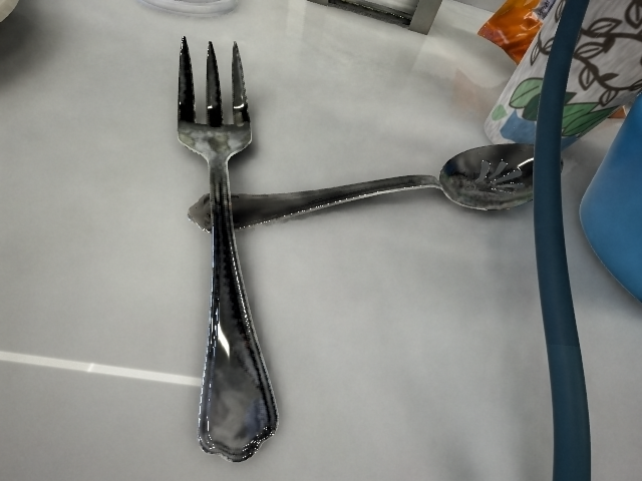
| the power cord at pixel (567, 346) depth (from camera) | 8.8 centimetres |
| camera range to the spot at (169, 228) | 13.6 centimetres |
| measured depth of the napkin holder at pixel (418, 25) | 32.8 centimetres |
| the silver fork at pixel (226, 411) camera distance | 9.8 centimetres |
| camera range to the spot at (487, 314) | 14.6 centimetres |
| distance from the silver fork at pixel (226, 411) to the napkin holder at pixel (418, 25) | 39.8 centimetres |
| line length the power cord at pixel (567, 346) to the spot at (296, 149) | 15.7 centimetres |
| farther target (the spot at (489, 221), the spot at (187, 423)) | The spot at (489, 221) |
